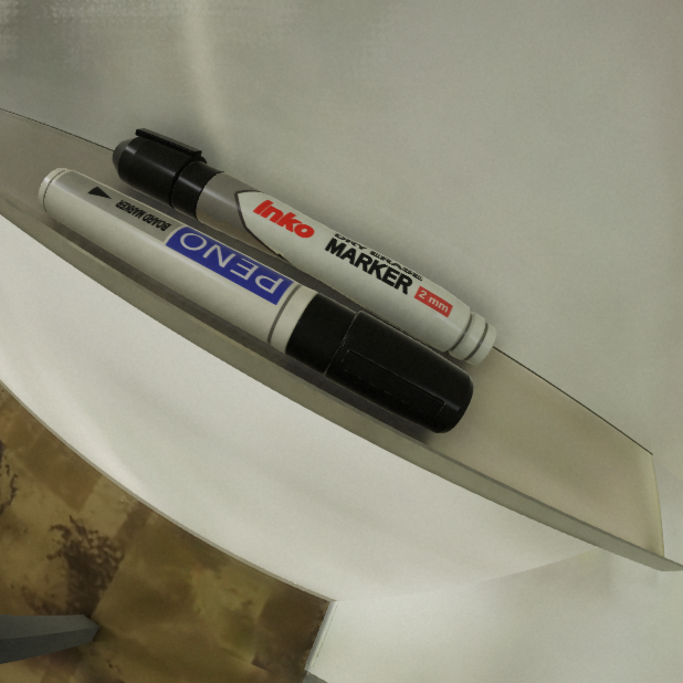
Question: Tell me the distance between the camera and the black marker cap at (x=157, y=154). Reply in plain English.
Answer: 96 millimeters.

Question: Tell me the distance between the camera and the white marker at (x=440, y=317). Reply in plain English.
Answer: 98 millimeters.

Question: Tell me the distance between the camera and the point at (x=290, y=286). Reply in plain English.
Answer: 81 millimeters.

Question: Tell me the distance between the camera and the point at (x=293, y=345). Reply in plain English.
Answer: 80 millimeters.

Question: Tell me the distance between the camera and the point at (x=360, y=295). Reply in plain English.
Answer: 101 millimeters.

